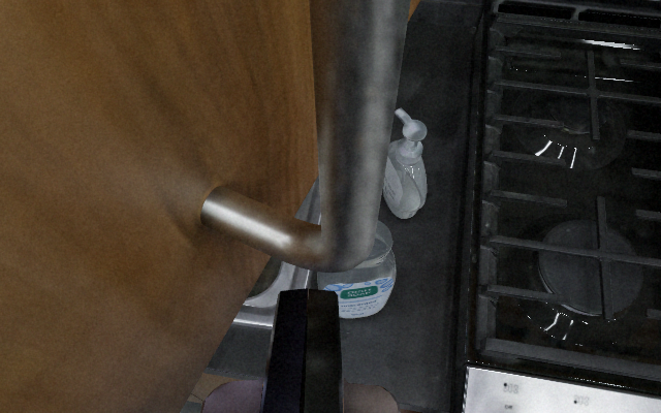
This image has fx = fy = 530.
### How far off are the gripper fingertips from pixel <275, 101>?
5.7 centimeters.

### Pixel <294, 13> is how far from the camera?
10.5 centimeters.

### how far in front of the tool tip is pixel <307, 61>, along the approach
1.9 centimeters.

